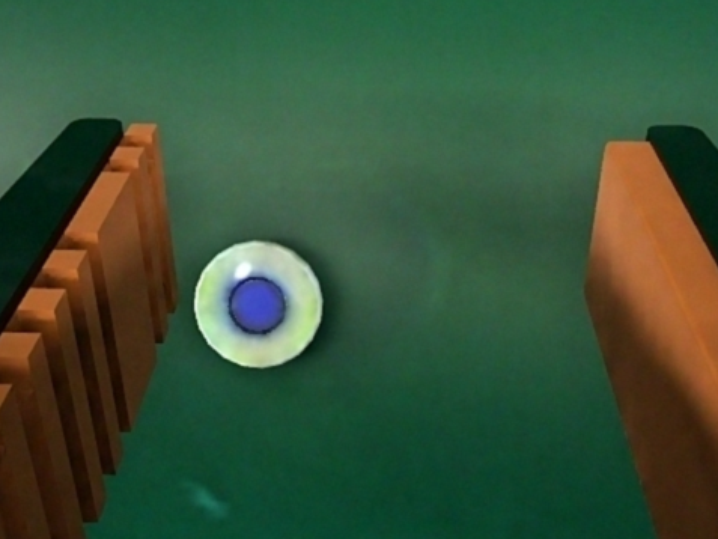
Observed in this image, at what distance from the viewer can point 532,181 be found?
10.4 cm

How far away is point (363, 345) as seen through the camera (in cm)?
10.8

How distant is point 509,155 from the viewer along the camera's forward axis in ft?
0.34

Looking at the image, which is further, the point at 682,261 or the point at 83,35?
the point at 83,35

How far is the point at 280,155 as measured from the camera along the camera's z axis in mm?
105

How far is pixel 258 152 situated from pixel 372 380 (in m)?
0.03

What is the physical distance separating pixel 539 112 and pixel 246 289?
1.53 inches

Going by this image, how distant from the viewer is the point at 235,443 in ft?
0.36

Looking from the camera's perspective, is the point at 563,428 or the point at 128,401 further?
the point at 563,428

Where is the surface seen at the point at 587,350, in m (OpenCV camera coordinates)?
(0.026, 0.009, 0.107)

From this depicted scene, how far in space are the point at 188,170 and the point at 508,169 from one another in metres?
0.04

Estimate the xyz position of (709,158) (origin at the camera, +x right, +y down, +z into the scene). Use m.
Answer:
(0.024, -0.008, 0.064)

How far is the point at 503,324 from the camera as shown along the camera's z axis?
0.11 meters

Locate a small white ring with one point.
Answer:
(259,328)

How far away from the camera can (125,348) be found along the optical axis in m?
0.06

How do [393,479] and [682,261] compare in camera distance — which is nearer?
[682,261]

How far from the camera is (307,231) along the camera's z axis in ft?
0.35
